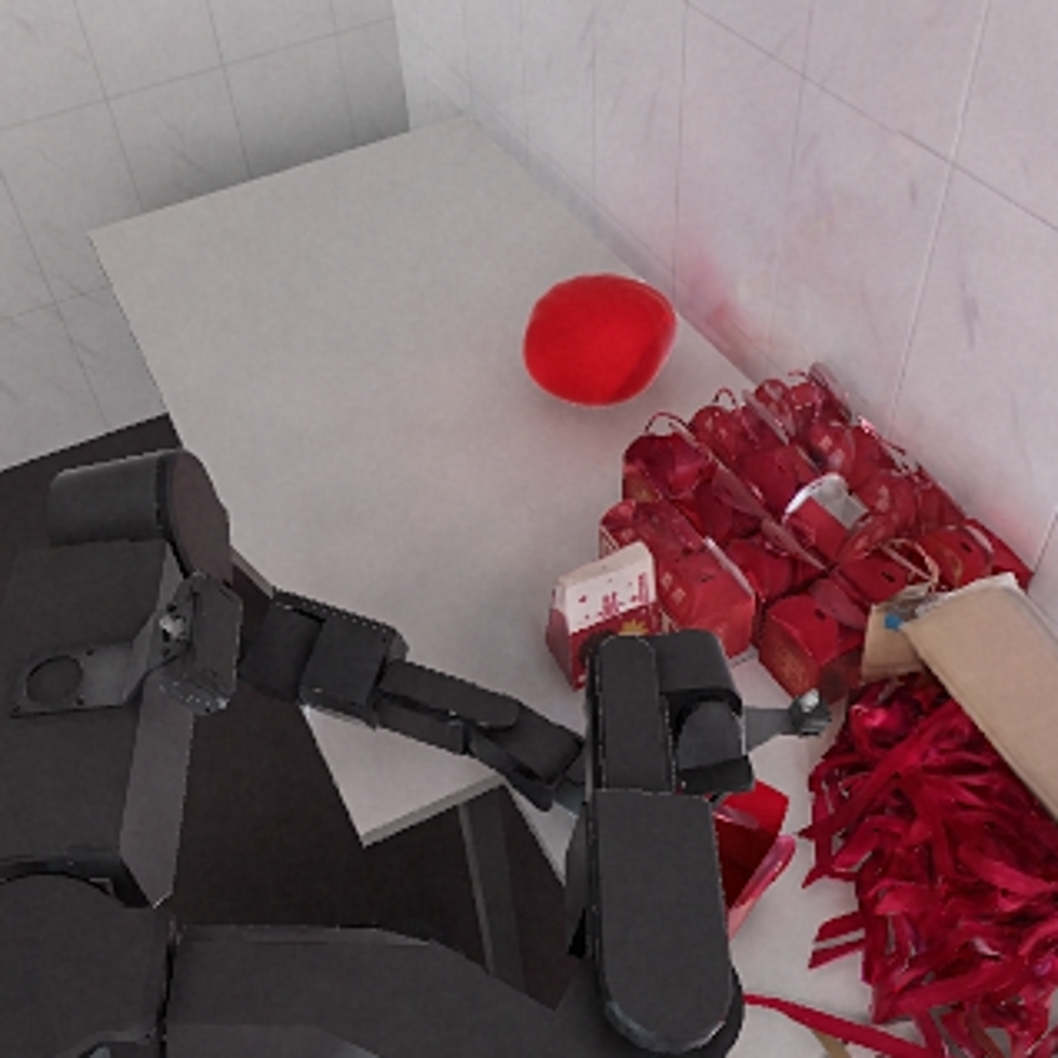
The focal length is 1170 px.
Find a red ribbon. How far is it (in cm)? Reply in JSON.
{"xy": [933, 996], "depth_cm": 106.5}
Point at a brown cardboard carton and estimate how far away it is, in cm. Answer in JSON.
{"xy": [986, 623], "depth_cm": 110.2}
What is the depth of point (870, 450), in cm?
144.5
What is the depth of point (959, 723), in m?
1.113
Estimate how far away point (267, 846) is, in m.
2.109
